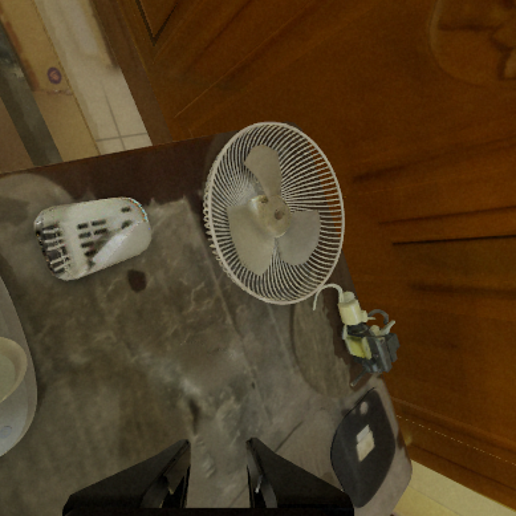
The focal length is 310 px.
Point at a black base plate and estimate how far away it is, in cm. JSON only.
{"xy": [372, 459], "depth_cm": 48.7}
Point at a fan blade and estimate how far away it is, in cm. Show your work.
Pixel: (267, 222)
Opposite edges: (253, 147), (285, 262)
Span in pixels = sqrt((285 - 253)^2 + (262 - 147)^2) = 119 px
Actual span: about 14.4 cm
Depth = focal length * actual span / span in pixels = 310 * 14.4 / 119 = 37.5 cm
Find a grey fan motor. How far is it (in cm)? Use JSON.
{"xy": [361, 340], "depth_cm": 42.9}
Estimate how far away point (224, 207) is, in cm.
35.8
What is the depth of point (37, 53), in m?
0.595
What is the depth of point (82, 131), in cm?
62.3
